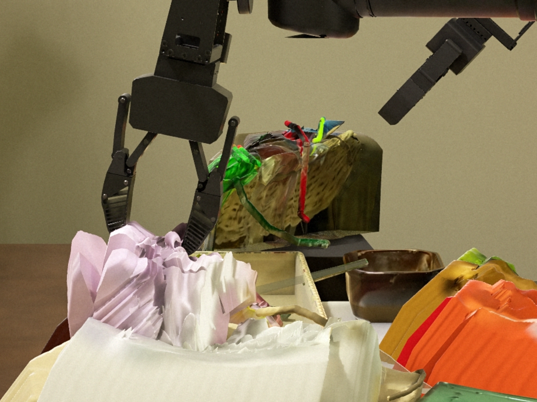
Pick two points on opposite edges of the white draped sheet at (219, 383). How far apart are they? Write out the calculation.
Real span: about 27.7 cm
Edges: (44, 383), (382, 383)
Apparent span = 382 - 44 = 338 px
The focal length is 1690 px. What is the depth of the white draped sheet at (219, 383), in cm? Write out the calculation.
Distance = focal length * real span / apparent span = 1690 * 27.7 / 338 = 138.5 cm
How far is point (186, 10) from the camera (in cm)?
136.9
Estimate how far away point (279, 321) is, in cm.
193.8
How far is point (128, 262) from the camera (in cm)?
137.6
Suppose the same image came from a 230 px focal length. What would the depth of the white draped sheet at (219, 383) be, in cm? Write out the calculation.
Distance = focal length * real span / apparent span = 230 * 27.7 / 338 = 18.8 cm
